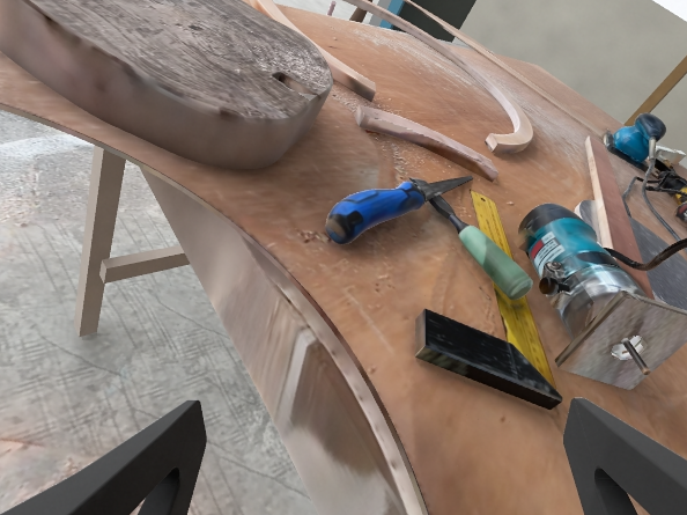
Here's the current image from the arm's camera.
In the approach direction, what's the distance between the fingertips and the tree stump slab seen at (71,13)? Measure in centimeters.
27.5 centimeters along the approach axis.

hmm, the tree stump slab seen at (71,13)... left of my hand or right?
Left, as far as I can tell.

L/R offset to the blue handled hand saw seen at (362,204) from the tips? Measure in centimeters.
1.3 centimeters to the left.

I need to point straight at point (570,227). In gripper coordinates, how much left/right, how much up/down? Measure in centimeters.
Aligning the claw with point (570,227) in gripper coordinates takes 19.9 centimeters to the right and 8.2 centimeters down.

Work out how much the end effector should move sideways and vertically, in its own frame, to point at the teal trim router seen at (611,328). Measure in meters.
The gripper should go 0.187 meters to the right and 0.120 meters down.

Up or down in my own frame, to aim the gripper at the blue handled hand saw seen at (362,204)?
In the tool frame, the vertical direction toward the blue handled hand saw seen at (362,204) is down.

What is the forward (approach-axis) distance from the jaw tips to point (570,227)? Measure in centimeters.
Looks like 34.2 centimeters.

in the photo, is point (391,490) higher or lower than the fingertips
Point (391,490) is lower in the photo.

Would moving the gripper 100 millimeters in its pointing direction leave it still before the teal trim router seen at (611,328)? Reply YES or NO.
YES

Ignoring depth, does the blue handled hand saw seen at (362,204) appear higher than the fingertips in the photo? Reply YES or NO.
YES.

